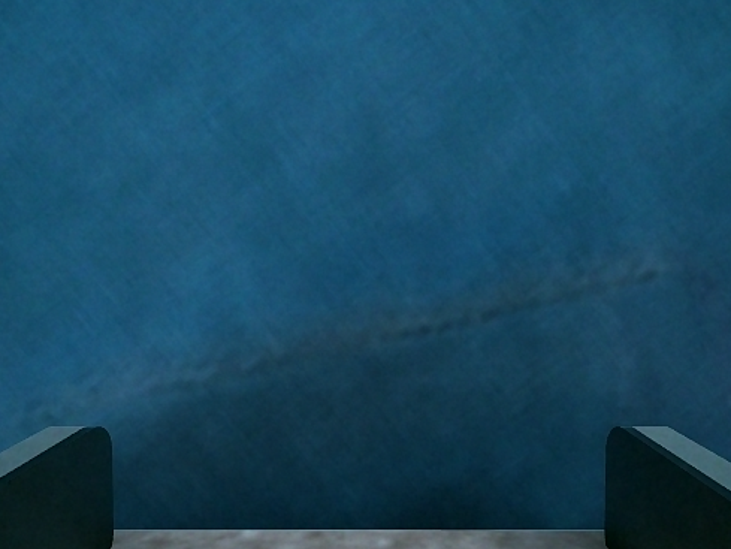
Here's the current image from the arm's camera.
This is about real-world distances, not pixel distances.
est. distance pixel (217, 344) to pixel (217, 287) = 1.3 cm
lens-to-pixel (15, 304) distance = 10.9 cm
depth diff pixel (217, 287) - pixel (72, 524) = 4.3 cm
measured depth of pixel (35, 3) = 10.2 cm
